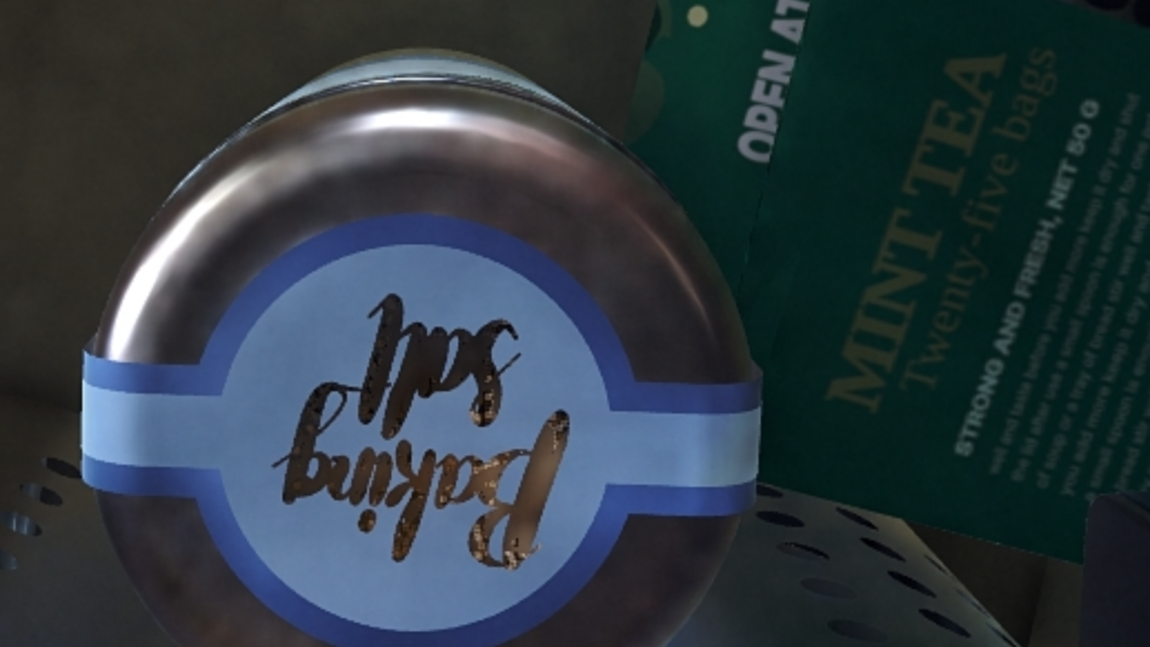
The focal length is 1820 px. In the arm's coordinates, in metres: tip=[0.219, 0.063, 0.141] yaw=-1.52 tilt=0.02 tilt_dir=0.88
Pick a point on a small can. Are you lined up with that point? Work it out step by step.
Small can: pixel (403, 356)
Going straight down, the gripper lands at: (403, 434)
Gap right in the picture ~ -0.001 m
Gap up in the picture ~ 0.007 m
Picture right, in the arm's axes = (cos(yaw), sin(yaw)) = (cos(-1.52), sin(-1.52)) = (0.051, -0.999)
Picture up, in the arm's axes = (-sin(yaw), cos(yaw)) = (0.999, 0.051)
Move = gap right * picture right + gap up * picture up = -0.001 * (0.051, -0.999) + 0.007 * (0.999, 0.051) = (0.007, 0.001) m
Target = tip + move = (0.219, 0.063) + (0.007, 0.001) = (0.226, 0.064) m
Distance to move = sqrt(0.007**2 + 0.001**2) = 0.007 m
Lined up (within 0.02 m)? 0.007 < 0.02, so yes
